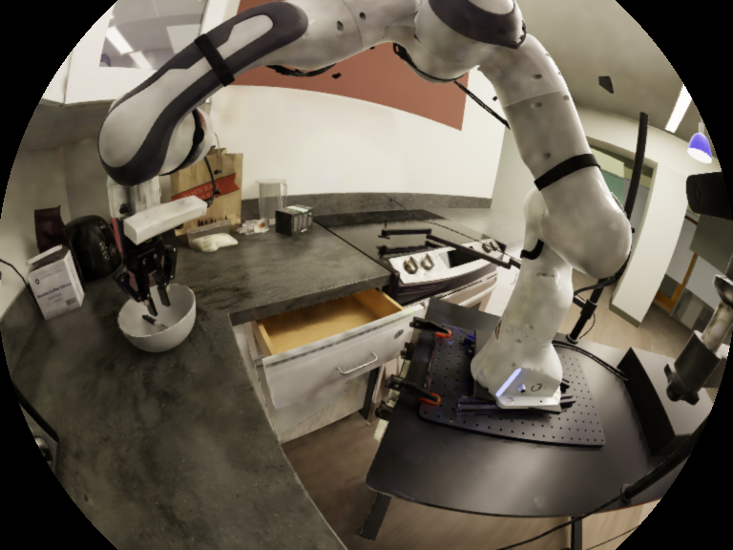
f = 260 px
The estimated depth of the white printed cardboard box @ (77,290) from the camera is 36.3 cm.
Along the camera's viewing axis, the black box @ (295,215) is 88.4 cm out.
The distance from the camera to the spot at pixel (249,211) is 100.5 cm.
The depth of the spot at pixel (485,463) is 31.7 cm.
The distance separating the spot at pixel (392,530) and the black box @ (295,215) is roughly 131.5 cm.
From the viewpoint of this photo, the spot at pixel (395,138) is 129.0 cm away.
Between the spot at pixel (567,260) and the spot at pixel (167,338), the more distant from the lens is the spot at pixel (167,338).
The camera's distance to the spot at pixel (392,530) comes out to 65.6 cm.
